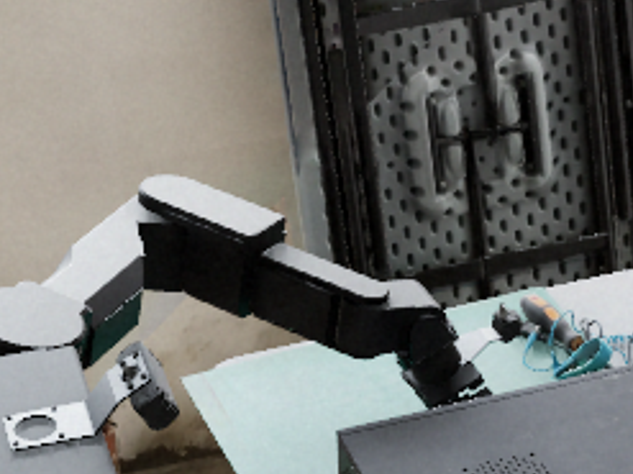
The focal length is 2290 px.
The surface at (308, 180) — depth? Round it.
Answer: Depth: 345 centimetres.
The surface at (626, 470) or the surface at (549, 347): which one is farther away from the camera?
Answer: the surface at (549, 347)
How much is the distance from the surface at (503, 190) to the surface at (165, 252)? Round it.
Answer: Around 114 centimetres, point to point.
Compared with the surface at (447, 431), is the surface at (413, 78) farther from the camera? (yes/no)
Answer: Yes
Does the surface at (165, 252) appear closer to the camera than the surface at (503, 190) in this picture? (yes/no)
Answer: Yes
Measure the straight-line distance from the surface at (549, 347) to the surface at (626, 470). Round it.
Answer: My estimate is 50 centimetres.
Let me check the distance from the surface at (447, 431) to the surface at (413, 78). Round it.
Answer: 121 centimetres
